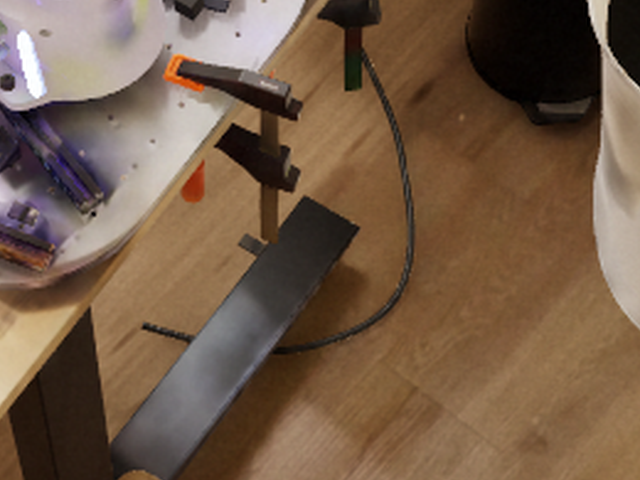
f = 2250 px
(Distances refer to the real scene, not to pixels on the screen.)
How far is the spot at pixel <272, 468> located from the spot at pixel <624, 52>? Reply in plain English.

They're about 0.76 m apart.

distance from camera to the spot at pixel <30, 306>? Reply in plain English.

Approximately 1.74 m.

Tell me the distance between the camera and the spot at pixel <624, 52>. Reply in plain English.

Approximately 2.00 m.

